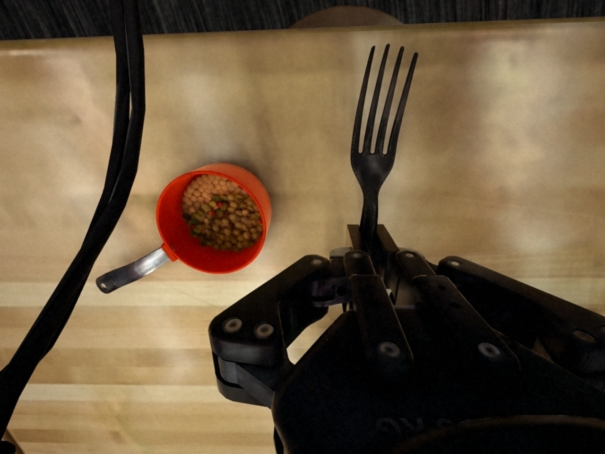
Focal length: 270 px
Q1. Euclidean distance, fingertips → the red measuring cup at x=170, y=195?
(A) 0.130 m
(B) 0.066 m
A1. (A) 0.130 m

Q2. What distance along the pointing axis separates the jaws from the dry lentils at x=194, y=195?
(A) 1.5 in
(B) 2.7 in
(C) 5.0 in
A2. (A) 1.5 in

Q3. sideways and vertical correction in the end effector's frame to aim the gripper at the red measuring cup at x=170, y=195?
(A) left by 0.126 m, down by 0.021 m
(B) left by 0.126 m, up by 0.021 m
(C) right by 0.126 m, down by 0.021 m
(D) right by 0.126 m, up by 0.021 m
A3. (B) left by 0.126 m, up by 0.021 m

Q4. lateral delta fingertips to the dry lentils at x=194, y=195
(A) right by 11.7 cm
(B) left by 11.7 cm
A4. (B) left by 11.7 cm

